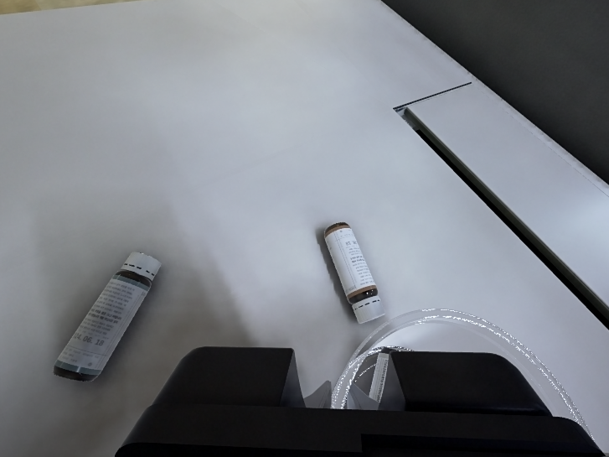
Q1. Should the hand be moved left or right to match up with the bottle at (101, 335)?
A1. Left, that's it.

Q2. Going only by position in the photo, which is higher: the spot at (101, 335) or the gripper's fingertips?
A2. The spot at (101, 335) is higher in the photo.

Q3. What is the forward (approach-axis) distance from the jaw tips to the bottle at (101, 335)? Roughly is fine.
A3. I'd say 2 centimeters.

